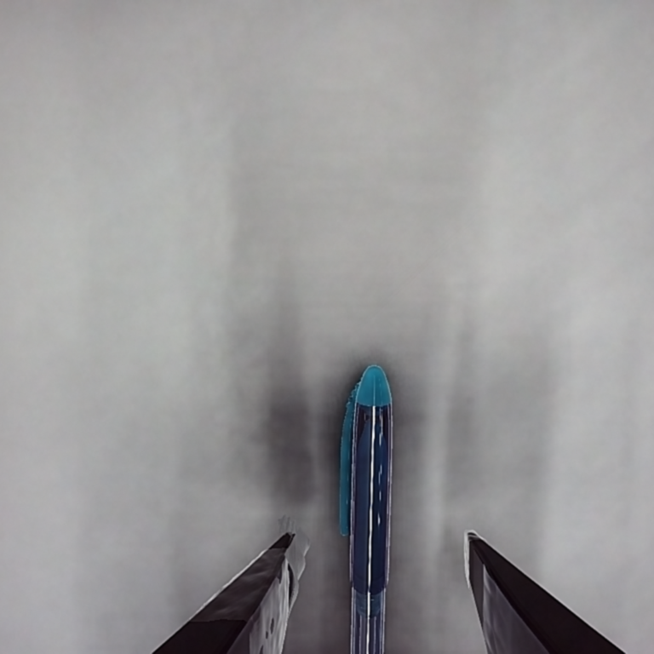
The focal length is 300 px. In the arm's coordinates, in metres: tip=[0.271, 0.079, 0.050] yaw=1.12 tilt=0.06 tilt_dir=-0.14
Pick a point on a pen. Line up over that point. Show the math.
Pen: at (369, 643)
Spot straight below the gripper: (379, 536)
Error right in the image ~ -0.003 m
Error up in the image ~ -0.034 m
Image right, in the arm's axes = (cos(yaw), sin(yaw)) = (cos(1.12), sin(1.12)) = (0.436, 0.900)
Image up, in the arm's axes = (-sin(yaw), cos(yaw)) = (-0.900, 0.436)
Move = error right * image right + error up * image up = -0.003 * (0.436, 0.900) + (-0.034) * (-0.900, 0.436) = (0.029, -0.018) m
New position = tip + move = (0.271, 0.079) + (0.029, -0.018) = (0.300, 0.061) m
Length of the move = sqrt(0.029**2 + (-0.018)**2) = 0.034 m
Lined up before the move (within 0.02 m)? 0.034 >= 0.02, so no
